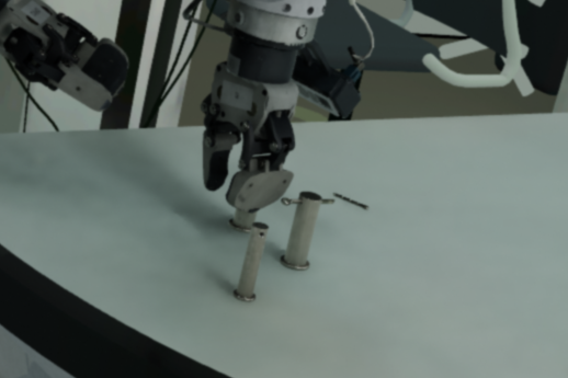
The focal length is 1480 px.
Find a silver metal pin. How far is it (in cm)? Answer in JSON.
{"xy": [302, 243], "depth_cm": 125.7}
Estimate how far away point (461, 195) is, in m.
1.549
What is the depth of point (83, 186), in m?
1.327
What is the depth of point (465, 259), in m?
1.380
